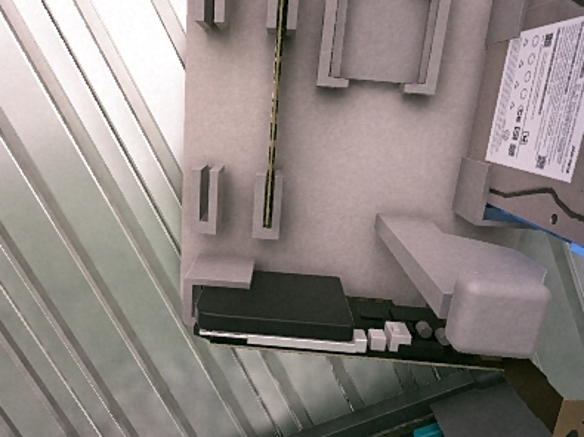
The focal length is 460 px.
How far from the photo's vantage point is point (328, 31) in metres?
0.248

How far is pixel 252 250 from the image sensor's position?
0.290 m

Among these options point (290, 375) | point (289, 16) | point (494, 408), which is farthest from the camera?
point (290, 375)

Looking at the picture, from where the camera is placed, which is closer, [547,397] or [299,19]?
[547,397]

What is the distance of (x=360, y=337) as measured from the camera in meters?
0.222

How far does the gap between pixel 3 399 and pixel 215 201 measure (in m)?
0.225

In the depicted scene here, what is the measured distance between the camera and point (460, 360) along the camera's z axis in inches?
8.96

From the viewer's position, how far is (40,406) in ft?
1.055

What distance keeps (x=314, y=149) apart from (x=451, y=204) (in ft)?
0.294

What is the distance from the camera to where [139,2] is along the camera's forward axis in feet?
0.851

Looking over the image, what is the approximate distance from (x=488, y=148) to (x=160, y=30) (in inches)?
7.51

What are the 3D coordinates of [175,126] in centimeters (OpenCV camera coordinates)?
(-7.0, -5.5, 27.6)

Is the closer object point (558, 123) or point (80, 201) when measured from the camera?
point (558, 123)

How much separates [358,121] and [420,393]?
183 millimetres

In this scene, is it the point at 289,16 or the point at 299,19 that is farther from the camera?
the point at 299,19

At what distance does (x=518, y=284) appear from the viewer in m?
0.154

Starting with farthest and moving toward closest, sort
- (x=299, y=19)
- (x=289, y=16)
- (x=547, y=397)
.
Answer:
(x=299, y=19), (x=289, y=16), (x=547, y=397)

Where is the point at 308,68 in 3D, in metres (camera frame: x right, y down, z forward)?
(0.009, -0.084, 0.264)

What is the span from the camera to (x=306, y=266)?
29.3cm

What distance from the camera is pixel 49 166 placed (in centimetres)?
28.0

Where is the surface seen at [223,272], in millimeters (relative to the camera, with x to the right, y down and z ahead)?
(-39, 31, 261)

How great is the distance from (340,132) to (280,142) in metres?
0.036

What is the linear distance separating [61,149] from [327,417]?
0.827 ft
